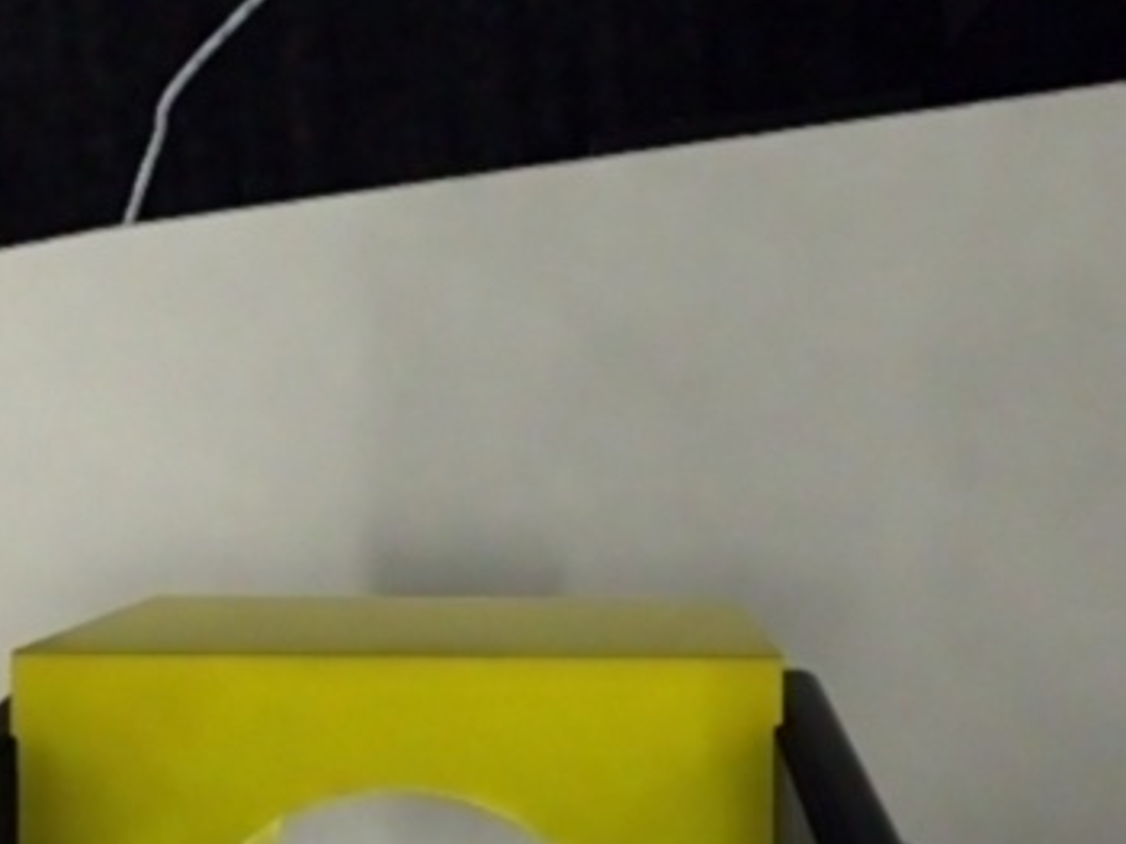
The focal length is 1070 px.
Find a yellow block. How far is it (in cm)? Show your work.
Location: (643, 771)
Endpoints: (19, 789), (772, 795)
Apparent size = sqrt((772 - 19)^2 + (795 - 789)^2) = 753 px
Physical size: about 6.0 cm
Distance = focal length * physical size / apparent size = 1070 * 6.0 / 753 = 8.5 cm
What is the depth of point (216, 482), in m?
0.144
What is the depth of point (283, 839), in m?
0.144
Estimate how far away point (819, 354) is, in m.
0.141
